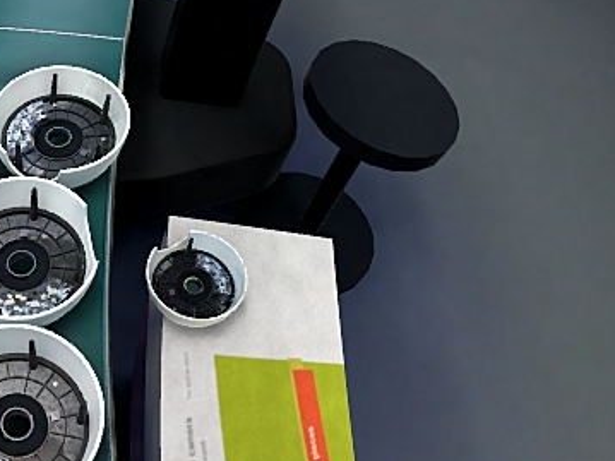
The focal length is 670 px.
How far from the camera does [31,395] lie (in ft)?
1.389

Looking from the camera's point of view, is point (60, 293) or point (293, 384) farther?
point (293, 384)

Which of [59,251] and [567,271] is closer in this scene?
[59,251]

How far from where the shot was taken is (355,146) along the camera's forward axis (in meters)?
1.119

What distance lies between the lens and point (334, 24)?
2075mm

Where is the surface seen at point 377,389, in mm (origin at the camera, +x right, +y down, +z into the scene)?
(145, 335, 1378)

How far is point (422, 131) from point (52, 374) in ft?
2.876

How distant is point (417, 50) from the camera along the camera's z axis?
2.152 meters

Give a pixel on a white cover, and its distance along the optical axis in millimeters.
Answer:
(5, 412), 407 millimeters

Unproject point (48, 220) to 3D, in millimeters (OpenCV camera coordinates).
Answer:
(-203, -12, 502)

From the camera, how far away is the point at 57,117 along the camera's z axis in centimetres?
56.3

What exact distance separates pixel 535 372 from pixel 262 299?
98.6 centimetres

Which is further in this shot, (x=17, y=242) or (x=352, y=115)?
(x=352, y=115)

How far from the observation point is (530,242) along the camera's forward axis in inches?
71.16

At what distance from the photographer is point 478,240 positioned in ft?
5.702

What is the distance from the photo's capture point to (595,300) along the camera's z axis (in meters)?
1.769

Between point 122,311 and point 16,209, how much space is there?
83.3 cm

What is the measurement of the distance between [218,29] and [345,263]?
1.992ft
